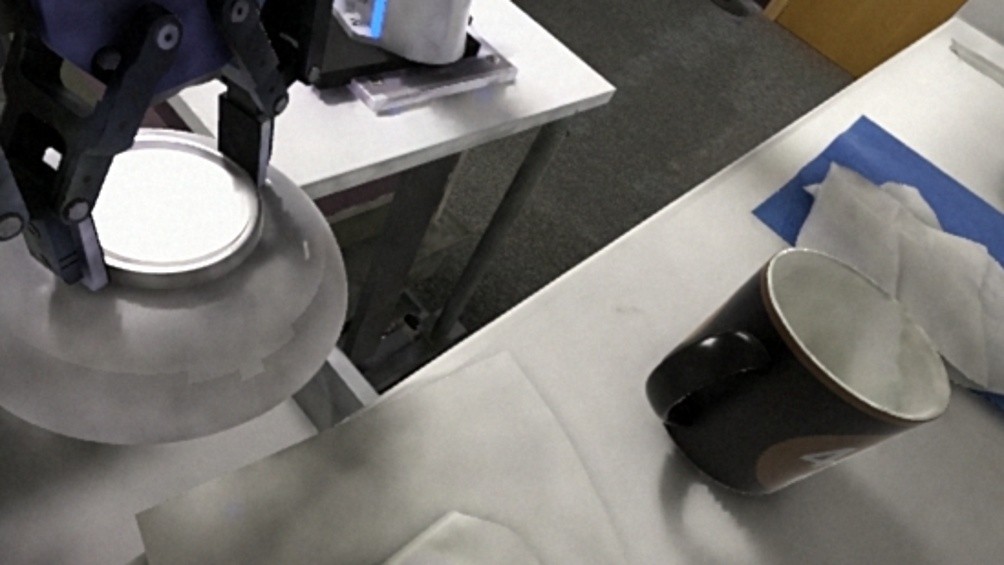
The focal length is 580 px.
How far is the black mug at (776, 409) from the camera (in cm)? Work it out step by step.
Physical span ≈ 12.4 cm
Endpoints: (705, 475), (896, 300)
Span in the image = sqrt((896 - 705)^2 + (475 - 300)^2) = 259 px
Distance = focal length * physical span / span in the image = 580 * 12.4 / 259 = 27.8 cm
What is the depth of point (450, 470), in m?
0.24
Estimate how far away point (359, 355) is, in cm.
112.3
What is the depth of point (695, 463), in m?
0.29
